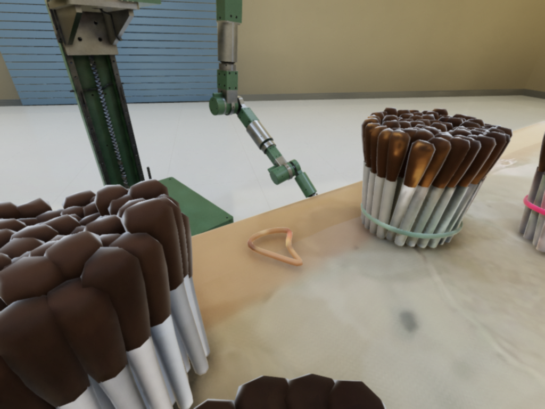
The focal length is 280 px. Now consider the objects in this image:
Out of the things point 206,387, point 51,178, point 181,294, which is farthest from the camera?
point 51,178

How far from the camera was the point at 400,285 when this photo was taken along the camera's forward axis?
12.3cm

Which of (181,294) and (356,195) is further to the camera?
(356,195)

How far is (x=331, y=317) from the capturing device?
0.109m

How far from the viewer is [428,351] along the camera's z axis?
0.097 meters

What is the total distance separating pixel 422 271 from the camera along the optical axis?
0.429 feet

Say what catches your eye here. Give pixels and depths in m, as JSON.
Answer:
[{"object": "pale orange rubber band", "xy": [286, 259], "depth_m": 0.131}]

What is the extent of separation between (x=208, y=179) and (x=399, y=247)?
188.4 cm

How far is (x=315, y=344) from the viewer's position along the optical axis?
9.9 cm

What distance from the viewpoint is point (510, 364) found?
0.094m

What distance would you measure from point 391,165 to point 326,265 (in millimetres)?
55

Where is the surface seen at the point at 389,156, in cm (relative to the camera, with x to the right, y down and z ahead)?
(5.2, -2.1, 12.4)

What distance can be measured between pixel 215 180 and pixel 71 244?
194.4 centimetres

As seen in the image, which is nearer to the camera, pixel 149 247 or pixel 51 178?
pixel 149 247

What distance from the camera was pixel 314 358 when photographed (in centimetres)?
9.5

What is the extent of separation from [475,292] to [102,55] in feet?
3.768

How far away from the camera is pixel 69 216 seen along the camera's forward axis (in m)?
0.063

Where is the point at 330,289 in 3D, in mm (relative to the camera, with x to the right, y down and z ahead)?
(25, 37, 121)
